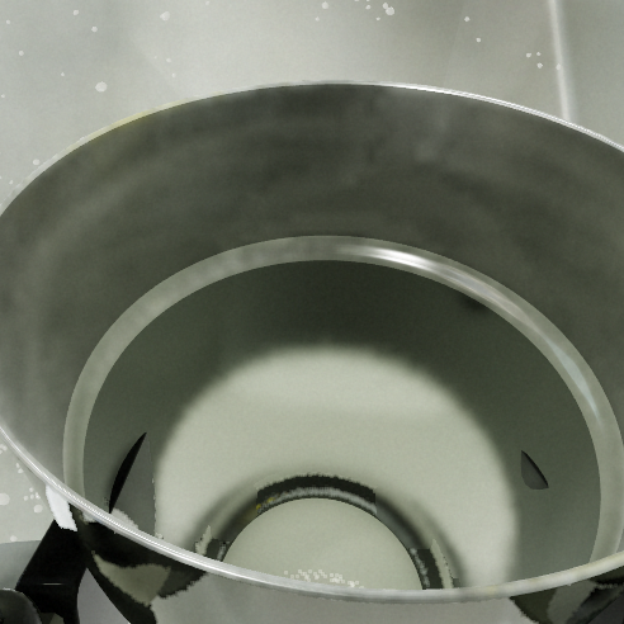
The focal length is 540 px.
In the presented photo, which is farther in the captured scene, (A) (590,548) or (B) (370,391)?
(B) (370,391)

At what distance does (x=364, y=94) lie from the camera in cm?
7.7

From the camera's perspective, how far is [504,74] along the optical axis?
1.083 feet

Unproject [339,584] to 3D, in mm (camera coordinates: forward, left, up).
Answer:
(119, -6, -60)

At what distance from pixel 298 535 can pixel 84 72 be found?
11.49 inches

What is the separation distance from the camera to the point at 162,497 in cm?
9.8

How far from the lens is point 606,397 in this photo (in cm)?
6.9

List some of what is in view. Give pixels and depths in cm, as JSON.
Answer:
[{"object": "silver cup", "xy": [341, 520], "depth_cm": 13.0}]

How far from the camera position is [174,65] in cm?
31.4

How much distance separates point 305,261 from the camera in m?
0.10

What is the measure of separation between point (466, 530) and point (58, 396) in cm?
8.3

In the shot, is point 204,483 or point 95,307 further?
point 204,483

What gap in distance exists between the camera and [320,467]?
134mm

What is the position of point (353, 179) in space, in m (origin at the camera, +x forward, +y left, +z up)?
(0.086, -0.006, 0.021)

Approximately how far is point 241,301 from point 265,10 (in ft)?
0.95

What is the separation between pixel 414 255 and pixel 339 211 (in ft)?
0.05

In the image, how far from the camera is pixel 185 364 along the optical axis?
94mm

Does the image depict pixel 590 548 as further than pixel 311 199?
No
